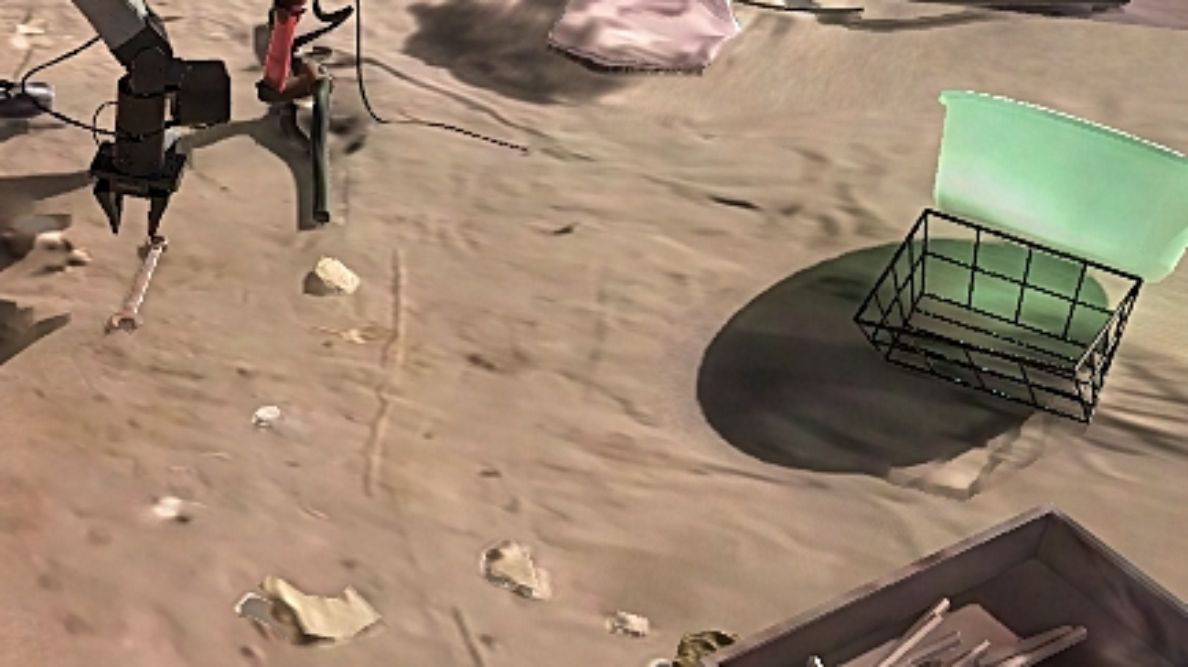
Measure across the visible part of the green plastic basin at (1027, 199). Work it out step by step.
Actual size ≈ 15.6 cm
Edges: (1038, 243), (1080, 119)
Apparent size = √((1080 − 1038)² + (243 − 119)²) = 131 px
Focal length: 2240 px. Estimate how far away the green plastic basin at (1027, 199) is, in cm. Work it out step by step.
Distance from the camera = focal length × actual size / apparent size = 2240 × 15.6 / 131 = 266.7 cm
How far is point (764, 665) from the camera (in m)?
2.114
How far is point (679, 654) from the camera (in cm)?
217.7
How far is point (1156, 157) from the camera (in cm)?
258.9
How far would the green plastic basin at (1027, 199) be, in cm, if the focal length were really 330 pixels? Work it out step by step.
Distance from the camera = focal length × actual size / apparent size = 330 × 15.6 / 131 = 39.3 cm
